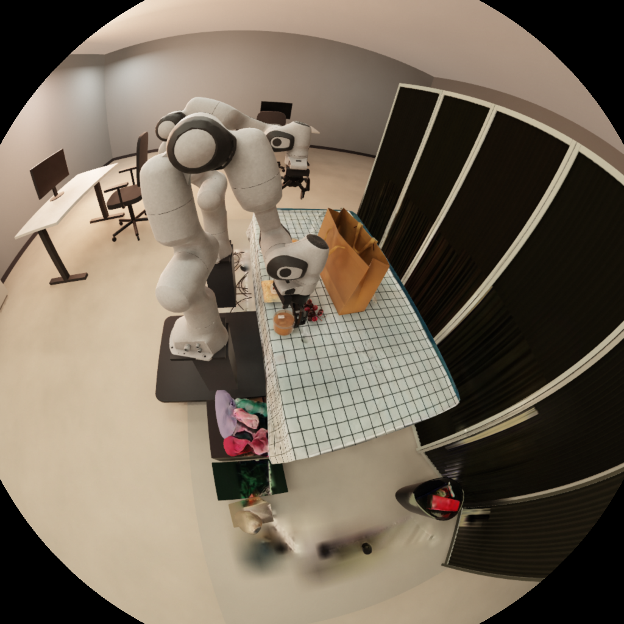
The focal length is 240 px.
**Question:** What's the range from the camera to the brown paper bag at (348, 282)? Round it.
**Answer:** 0.92 m.

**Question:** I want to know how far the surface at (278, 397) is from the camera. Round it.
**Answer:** 0.78 m.

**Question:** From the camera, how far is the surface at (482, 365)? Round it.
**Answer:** 0.91 m.

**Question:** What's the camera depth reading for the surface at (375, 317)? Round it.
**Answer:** 1.03 m.

